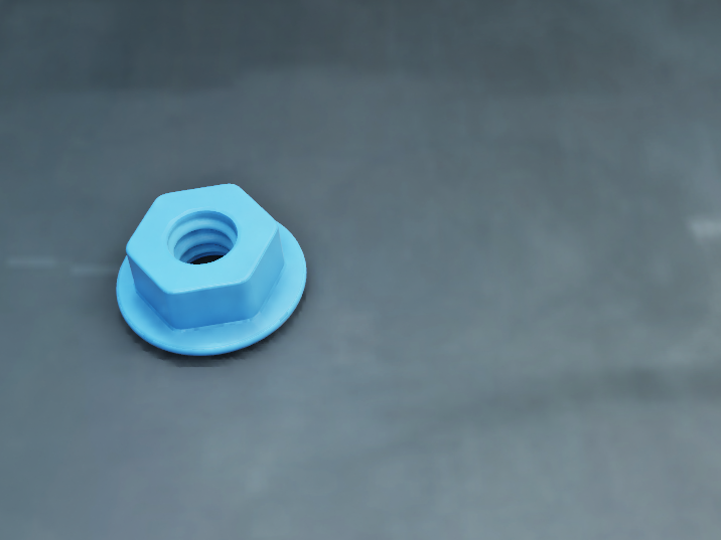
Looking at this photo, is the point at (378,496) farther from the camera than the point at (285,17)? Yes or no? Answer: no
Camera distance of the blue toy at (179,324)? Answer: 0.282 m, roughly.
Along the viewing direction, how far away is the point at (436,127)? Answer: It's roughly 0.316 m from the lens.
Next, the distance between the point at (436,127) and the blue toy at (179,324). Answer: About 0.069 m apart.
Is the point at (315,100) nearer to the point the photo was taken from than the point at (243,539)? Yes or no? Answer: no
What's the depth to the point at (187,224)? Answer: Around 0.289 m.
